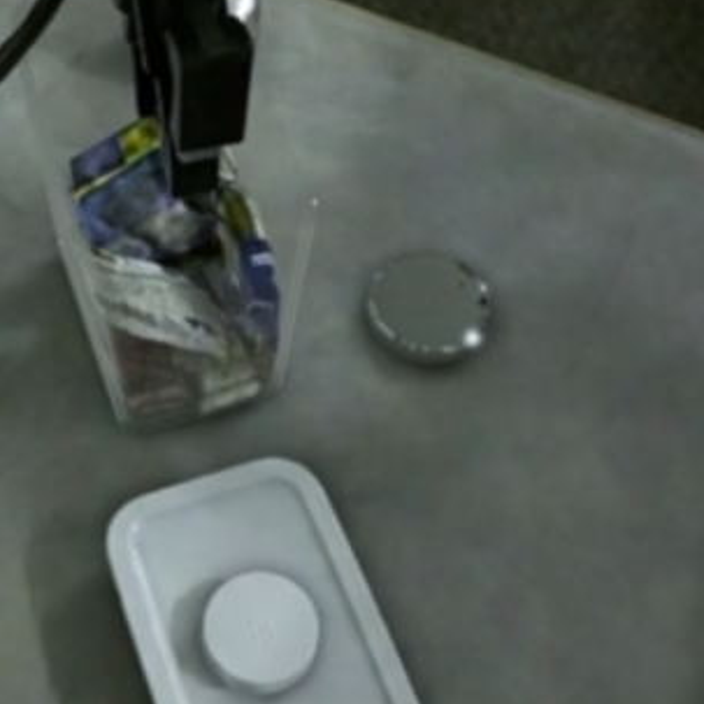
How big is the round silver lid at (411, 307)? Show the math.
Real size ≈ 6.4 cm
Edge pixels: (367, 307), (489, 307)
Apparent size = 489 − 367 = 122 px
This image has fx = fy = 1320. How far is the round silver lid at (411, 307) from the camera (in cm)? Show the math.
Depth = focal length × real size / apparent size = 1320 × 6.4 / 122 = 69.2 cm
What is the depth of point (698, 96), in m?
1.401
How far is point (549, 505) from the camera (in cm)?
65.0
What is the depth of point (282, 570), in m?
0.601
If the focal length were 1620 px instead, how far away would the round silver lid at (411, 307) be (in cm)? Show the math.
Depth = focal length × real size / apparent size = 1620 × 6.4 / 122 = 85.0 cm
